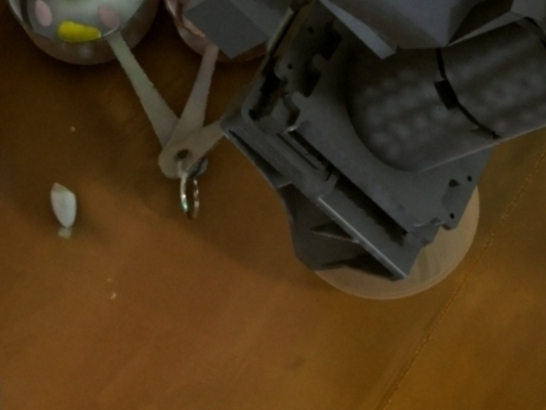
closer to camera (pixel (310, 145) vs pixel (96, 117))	pixel (310, 145)
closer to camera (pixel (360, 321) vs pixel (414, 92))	pixel (414, 92)
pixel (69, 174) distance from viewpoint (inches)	35.1
